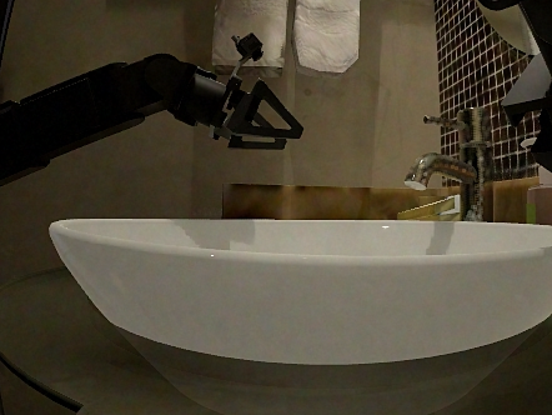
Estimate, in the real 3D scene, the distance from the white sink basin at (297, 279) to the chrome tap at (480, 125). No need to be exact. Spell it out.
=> Forty-six centimetres
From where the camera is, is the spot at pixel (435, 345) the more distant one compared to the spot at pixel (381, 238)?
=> No
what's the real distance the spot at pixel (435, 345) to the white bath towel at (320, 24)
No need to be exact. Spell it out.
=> Sixty-four centimetres
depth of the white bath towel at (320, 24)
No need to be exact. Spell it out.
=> Seventy centimetres
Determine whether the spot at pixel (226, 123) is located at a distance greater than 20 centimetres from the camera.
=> Yes
